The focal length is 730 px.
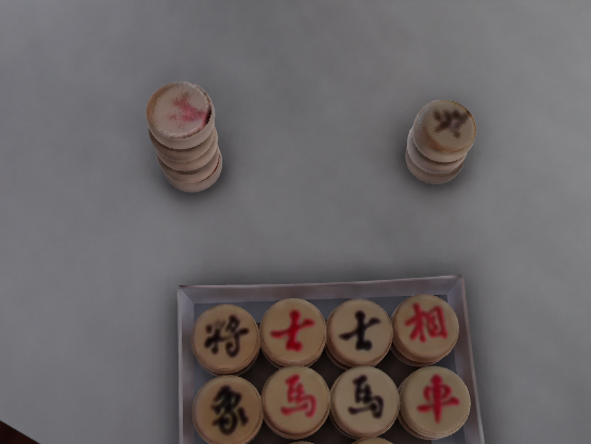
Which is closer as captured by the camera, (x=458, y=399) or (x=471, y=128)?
(x=458, y=399)

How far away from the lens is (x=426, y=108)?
1.015ft

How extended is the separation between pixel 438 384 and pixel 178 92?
5.95 inches

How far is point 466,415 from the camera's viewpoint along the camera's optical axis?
0.27 metres

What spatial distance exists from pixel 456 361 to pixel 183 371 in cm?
11.1

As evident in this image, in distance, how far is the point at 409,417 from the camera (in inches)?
10.69

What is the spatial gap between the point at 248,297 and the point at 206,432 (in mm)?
58

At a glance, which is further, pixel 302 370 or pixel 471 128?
pixel 471 128

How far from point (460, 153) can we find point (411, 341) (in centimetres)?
8.2

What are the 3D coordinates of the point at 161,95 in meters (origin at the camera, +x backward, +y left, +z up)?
(-0.284, 0.053, 0.049)

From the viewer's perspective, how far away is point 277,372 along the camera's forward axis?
276 millimetres

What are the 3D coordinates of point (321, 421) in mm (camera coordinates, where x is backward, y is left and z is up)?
(-270, -10, -74)

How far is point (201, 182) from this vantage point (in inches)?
12.47

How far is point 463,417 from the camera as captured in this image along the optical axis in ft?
0.89

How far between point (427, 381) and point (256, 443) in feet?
0.23

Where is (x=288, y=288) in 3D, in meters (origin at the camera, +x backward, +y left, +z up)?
(-0.289, 0.003, -0.026)

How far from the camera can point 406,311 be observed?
0.936 ft

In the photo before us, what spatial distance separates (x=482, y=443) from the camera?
0.886 feet

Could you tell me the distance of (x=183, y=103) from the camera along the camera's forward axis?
0.929 feet

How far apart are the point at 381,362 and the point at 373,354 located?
0.02 meters

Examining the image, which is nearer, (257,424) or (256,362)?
(257,424)
